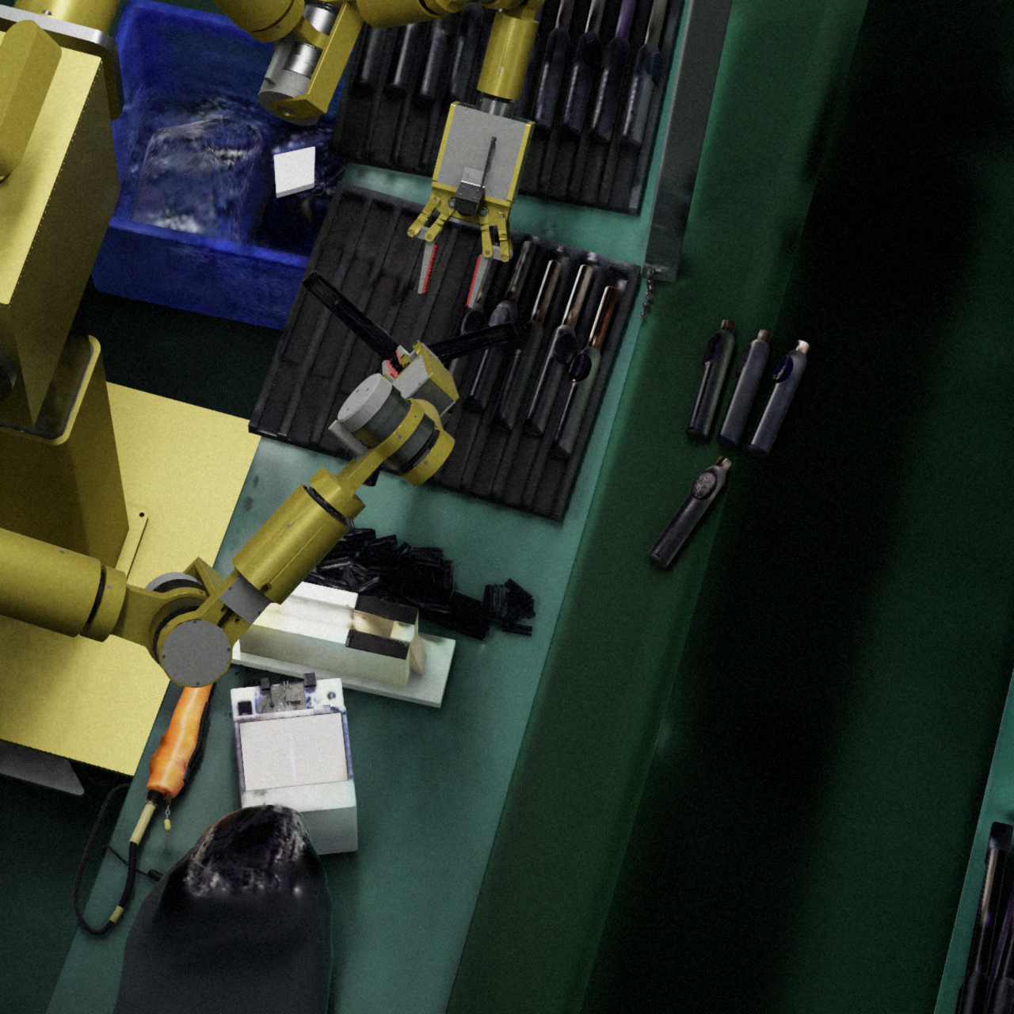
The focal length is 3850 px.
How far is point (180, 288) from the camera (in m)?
5.230
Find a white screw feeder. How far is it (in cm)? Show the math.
Pixel: (296, 749)
Endpoints: (237, 772), (351, 760)
Apparent size = √((351 - 237)² + (772 - 760)²) = 115 px
Actual size ≈ 12.1 cm
Distance from the camera = focal length · actual size / apparent size = 3850 · 12.1 / 115 = 405.1 cm
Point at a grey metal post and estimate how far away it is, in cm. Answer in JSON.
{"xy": [665, 212], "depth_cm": 435.5}
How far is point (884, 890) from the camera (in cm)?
421.0
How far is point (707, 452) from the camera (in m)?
4.417
